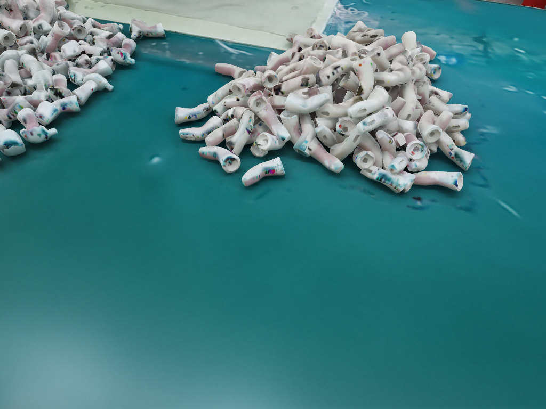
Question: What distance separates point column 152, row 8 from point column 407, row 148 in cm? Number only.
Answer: 23.0

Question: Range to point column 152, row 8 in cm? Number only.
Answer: 30.4

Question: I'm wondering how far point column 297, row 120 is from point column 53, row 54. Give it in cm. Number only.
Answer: 15.7

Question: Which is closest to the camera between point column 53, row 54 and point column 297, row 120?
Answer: point column 297, row 120

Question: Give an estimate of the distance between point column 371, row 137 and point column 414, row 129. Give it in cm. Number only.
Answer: 2.3

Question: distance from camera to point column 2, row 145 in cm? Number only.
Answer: 18.8

